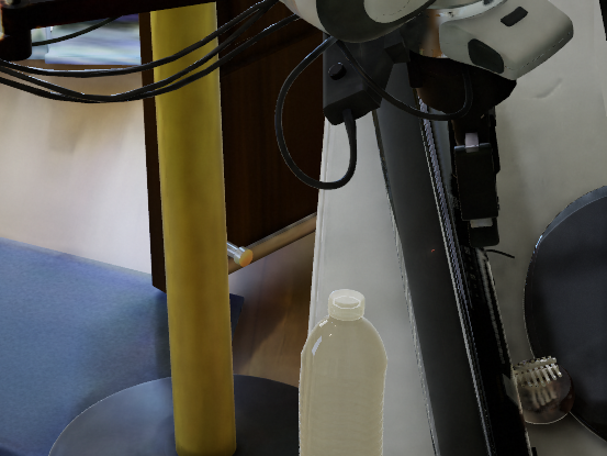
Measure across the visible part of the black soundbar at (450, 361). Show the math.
Physical span ≈ 7.7 cm
Endpoints: (418, 367), (509, 351)
Span in the image = √((509 − 418)² + (367 − 351)²) = 92 px
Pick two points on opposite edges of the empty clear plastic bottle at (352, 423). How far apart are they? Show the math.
Physical span ≈ 6.3 cm
Endpoints: (298, 422), (382, 425)
Span in the image = √((382 − 298)² + (425 − 422)²) = 84 px
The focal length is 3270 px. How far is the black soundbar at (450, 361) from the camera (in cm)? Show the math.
Depth = focal length × physical span ÷ span in the image = 3270 × 7.7 ÷ 92 = 273.7 cm
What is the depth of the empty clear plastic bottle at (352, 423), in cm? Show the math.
Depth = focal length × physical span ÷ span in the image = 3270 × 6.3 ÷ 84 = 245.2 cm
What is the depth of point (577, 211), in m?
2.846
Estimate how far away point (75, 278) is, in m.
3.965
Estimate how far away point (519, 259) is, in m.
2.804
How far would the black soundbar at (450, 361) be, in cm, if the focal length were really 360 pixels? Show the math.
Depth = focal length × physical span ÷ span in the image = 360 × 7.7 ÷ 92 = 30.1 cm
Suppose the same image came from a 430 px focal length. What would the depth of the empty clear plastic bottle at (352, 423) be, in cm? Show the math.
Depth = focal length × physical span ÷ span in the image = 430 × 6.3 ÷ 84 = 32.2 cm
